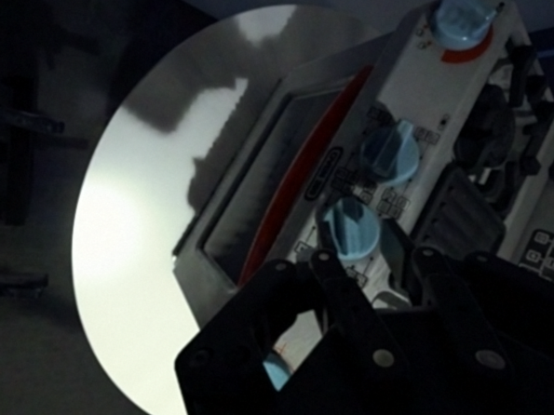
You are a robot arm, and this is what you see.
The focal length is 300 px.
Could you work out how far sideways the hand needs to shift to line up with point <398, 171>? Report lengths in millimeters.
37 right
The gripper must shift which way to line up with point <277, 211>, left or right?
left
How far back from the lens is point <344, 217>? Report lengths in millimeters. Digits only.
192
Forward gap along the approach axis between gripper tips and point <277, 211>? Report lengths in millimeters. Digits only.
92
